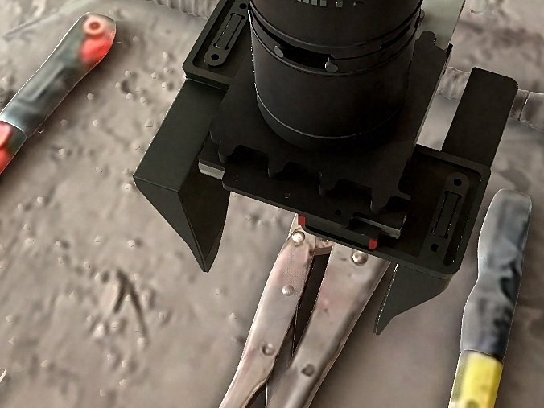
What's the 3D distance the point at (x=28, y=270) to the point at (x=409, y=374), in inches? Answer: That's roughly 8.4 inches.
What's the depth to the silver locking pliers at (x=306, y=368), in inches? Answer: It's roughly 16.3 inches from the lens.
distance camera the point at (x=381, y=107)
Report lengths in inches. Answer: Estimated at 11.4 inches.
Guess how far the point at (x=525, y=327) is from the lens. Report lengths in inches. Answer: 17.2 inches or so.
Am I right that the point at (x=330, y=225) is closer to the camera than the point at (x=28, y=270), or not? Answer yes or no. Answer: yes
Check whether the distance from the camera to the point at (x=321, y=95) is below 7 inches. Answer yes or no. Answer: no
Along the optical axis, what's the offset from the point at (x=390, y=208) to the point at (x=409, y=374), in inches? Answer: About 5.0 inches further away.
